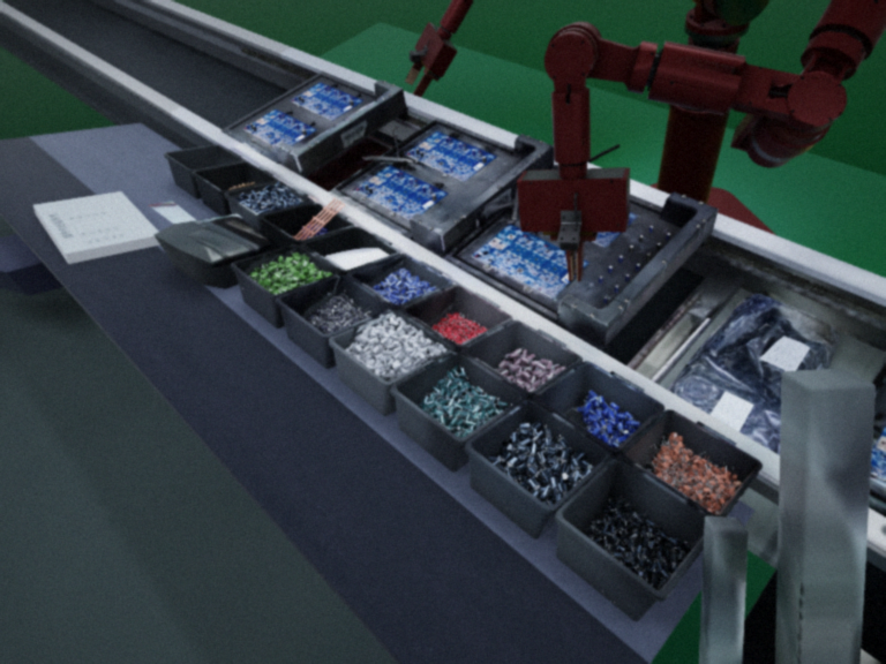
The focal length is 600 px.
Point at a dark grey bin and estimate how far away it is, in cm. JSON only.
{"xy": [443, 440], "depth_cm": 66.9}
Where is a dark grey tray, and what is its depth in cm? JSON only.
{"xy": [363, 115], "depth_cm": 123.2}
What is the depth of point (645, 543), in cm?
61.4
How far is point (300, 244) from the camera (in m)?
0.975
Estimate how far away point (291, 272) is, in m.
0.910
